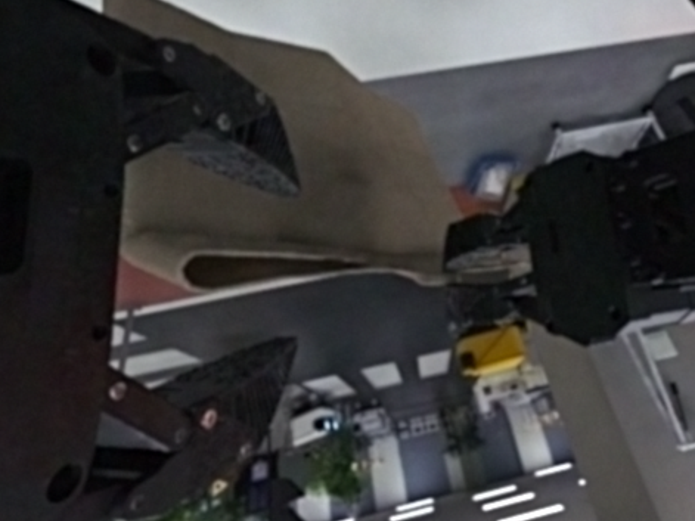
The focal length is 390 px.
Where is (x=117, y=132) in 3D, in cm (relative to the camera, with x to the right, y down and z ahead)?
(-3.9, -2.4, 7.9)

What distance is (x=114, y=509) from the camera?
0.340ft

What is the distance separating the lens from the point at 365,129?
1.500 ft

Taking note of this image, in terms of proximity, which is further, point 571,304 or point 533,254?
point 533,254

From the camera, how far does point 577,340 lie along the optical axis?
0.172 meters

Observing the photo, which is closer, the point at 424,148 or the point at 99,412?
the point at 99,412

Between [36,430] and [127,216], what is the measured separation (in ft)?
0.697

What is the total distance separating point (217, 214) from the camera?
29.5 centimetres

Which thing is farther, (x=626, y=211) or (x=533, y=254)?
(x=533, y=254)

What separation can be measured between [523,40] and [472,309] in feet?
1.958

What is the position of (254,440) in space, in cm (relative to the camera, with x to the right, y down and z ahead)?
(-2.8, 6.0, 15.1)

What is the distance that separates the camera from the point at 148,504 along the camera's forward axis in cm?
10.9

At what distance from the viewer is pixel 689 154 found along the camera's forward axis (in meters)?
0.088

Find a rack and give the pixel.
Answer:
(679,444)

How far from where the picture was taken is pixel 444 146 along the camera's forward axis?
1.983 meters

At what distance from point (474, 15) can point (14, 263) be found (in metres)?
0.687

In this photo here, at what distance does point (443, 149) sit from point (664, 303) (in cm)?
201.4

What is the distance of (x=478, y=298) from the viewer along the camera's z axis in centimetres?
24.0
